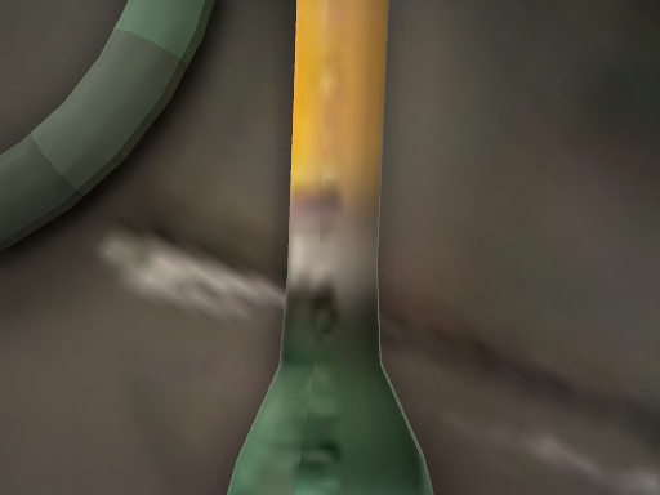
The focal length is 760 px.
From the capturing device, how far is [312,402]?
3.13 inches

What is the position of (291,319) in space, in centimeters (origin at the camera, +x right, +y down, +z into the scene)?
(-0.4, 0.8, 8.3)

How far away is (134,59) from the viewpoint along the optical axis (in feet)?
0.291

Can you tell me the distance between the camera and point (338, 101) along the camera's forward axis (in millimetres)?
79

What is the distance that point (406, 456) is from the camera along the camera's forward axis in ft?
0.260

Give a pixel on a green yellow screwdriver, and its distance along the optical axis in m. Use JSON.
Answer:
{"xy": [312, 407], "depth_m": 0.079}

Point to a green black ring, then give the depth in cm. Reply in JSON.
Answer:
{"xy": [27, 186], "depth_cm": 8.8}

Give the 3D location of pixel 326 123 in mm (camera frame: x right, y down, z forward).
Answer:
(0, -13, 79)

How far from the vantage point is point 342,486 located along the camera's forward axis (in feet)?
0.250

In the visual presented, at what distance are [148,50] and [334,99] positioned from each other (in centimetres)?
2.5

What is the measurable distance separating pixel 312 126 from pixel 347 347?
0.024 metres

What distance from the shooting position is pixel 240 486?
0.269 feet

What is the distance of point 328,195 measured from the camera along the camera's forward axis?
0.080m

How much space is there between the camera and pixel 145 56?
3.49 inches
